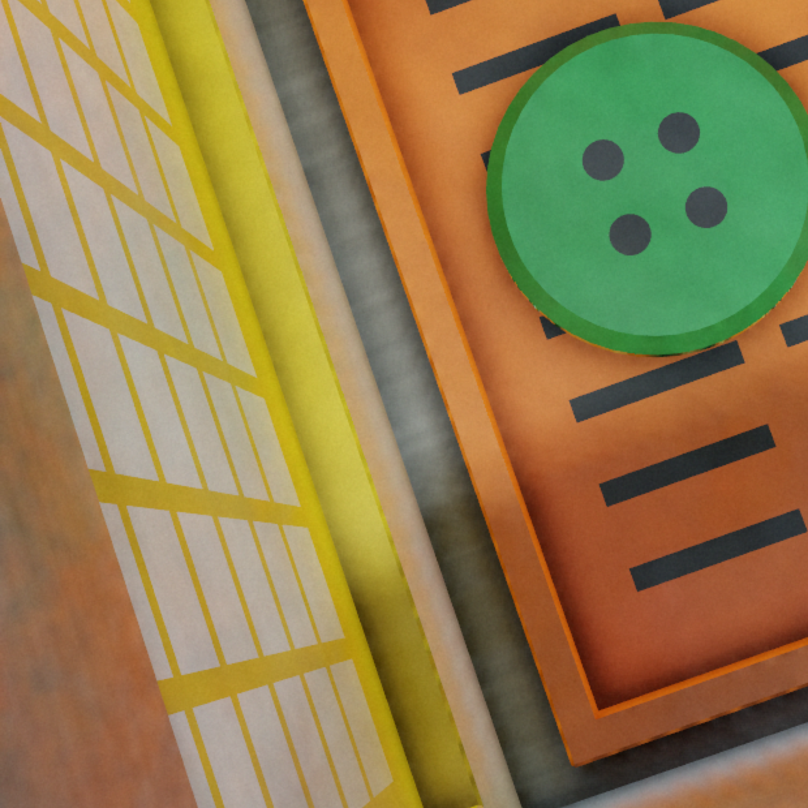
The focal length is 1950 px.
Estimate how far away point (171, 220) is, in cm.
13.1
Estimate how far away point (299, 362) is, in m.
0.153
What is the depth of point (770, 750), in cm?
16.4
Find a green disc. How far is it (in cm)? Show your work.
Pixel: (661, 224)
Edges: (655, 22), (655, 356)
Apparent size = 356 − 22 = 334 px
Real size ≈ 3.0 cm
Depth = focal length × real size ÷ apparent size = 1950 × 3.0 ÷ 334 = 17.5 cm
